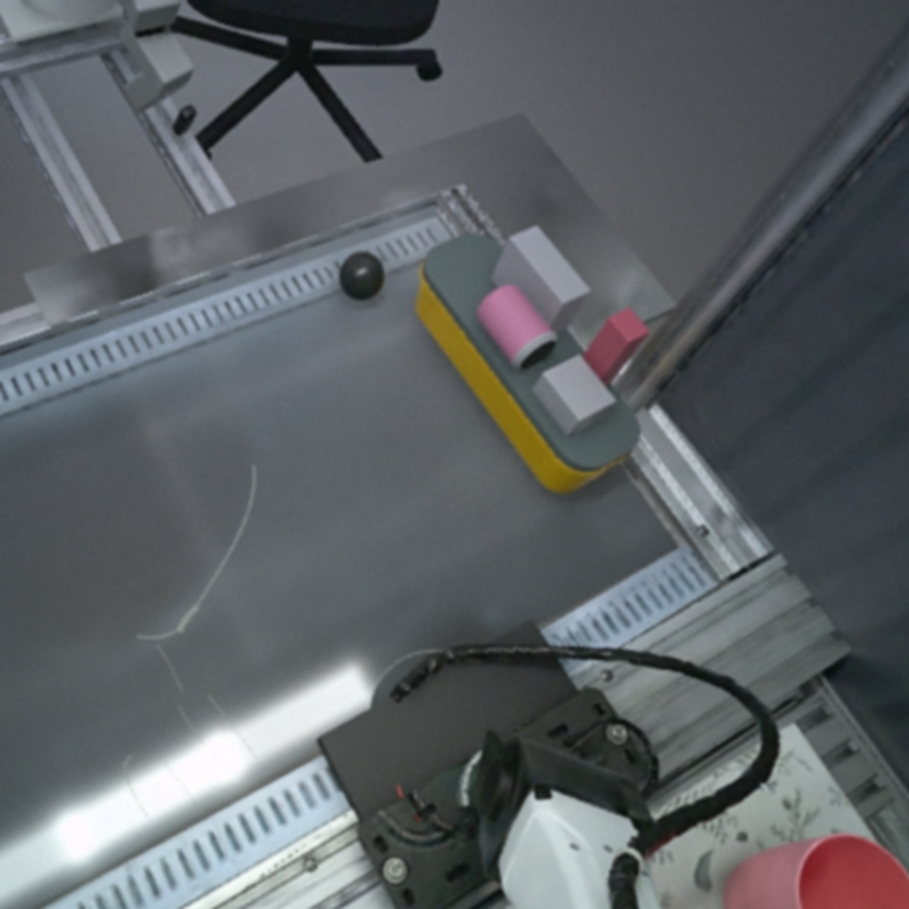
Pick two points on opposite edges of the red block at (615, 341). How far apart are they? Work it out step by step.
Physical size: about 5.4 cm
Endpoints: (593, 371), (636, 316)
Size in pixels = sqrt((636 - 593)^2 + (371 - 316)^2) = 70 px
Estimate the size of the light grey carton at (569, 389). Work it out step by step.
Physical size: about 5.3 cm
Endpoints: (552, 367), (595, 423)
Size in pixels = sqrt((595 - 552)^2 + (423 - 367)^2) = 71 px
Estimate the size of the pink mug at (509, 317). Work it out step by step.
Physical size: about 6.5 cm
Endpoints: (490, 292), (541, 360)
Size in pixels = sqrt((541 - 490)^2 + (360 - 292)^2) = 85 px
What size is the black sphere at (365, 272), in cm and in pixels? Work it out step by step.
Physical size: about 4.0 cm
Endpoints: (345, 293), (379, 259)
Size in pixels = sqrt((379 - 345)^2 + (293 - 259)^2) = 48 px
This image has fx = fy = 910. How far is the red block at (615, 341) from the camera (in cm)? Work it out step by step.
Distance from the camera = focal length * physical size / size in pixels = 910 * 5.4 / 70 = 70.2 cm
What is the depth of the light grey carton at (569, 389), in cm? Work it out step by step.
Distance from the camera = focal length * physical size / size in pixels = 910 * 5.3 / 71 = 67.9 cm
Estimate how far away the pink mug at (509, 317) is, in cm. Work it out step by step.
Distance from the camera = focal length * physical size / size in pixels = 910 * 6.5 / 85 = 69.6 cm
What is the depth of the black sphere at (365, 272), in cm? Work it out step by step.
Distance from the camera = focal length * physical size / size in pixels = 910 * 4.0 / 48 = 75.8 cm
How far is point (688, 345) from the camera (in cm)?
68.2
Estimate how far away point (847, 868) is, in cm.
57.2
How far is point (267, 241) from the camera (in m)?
0.803
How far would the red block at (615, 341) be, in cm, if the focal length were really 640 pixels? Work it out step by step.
Distance from the camera = focal length * physical size / size in pixels = 640 * 5.4 / 70 = 49.4 cm
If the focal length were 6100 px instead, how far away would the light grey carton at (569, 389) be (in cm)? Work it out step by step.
Distance from the camera = focal length * physical size / size in pixels = 6100 * 5.3 / 71 = 455.4 cm
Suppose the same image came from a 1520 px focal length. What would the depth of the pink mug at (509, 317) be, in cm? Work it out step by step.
Distance from the camera = focal length * physical size / size in pixels = 1520 * 6.5 / 85 = 116.2 cm
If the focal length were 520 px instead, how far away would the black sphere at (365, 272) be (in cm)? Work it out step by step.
Distance from the camera = focal length * physical size / size in pixels = 520 * 4.0 / 48 = 43.3 cm
